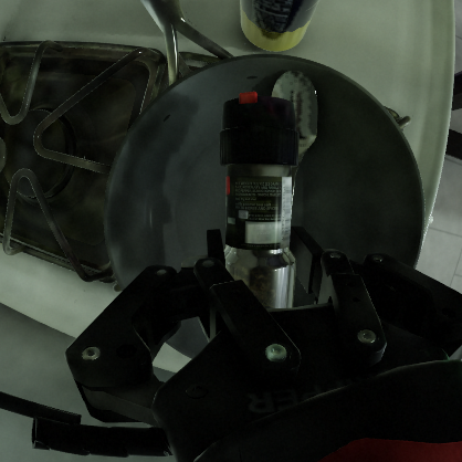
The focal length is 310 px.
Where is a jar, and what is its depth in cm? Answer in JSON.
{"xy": [250, 122], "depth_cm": 13.8}
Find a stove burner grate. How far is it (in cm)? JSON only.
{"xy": [161, 59], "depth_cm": 24.6}
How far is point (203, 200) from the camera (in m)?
0.220
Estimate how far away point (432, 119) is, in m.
0.222
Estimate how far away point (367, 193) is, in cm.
20.0
